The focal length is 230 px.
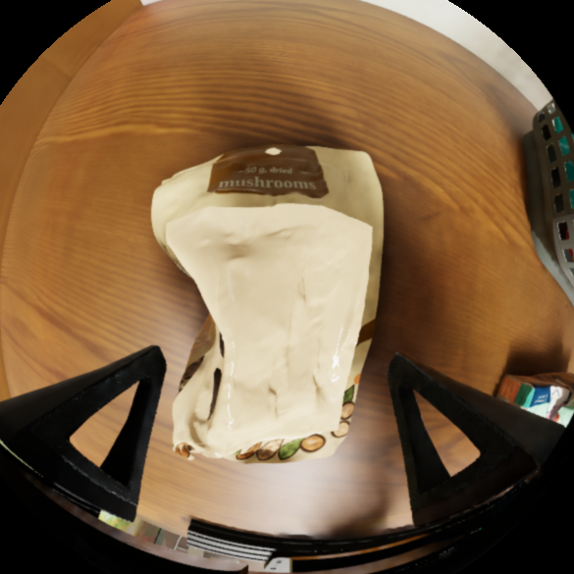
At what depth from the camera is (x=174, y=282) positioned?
14.5cm

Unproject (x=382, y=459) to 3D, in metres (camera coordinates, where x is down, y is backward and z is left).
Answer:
(0.154, -0.154, -0.087)

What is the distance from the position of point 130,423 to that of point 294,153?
0.170 m

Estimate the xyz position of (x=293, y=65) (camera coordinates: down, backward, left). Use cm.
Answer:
(-20.0, -14.0, -0.8)

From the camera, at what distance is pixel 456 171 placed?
0.146 meters

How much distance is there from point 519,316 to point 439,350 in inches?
4.94

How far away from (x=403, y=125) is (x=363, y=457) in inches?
11.21

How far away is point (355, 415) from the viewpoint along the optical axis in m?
0.151

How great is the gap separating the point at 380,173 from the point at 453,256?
8.7cm

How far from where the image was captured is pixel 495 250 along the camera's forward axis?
15.0 centimetres

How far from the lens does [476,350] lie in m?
0.152

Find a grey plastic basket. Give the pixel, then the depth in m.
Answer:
(536, 239), 0.146 m

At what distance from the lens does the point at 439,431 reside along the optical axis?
0.154m

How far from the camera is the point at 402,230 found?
0.482 ft

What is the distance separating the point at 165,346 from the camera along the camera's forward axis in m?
0.146
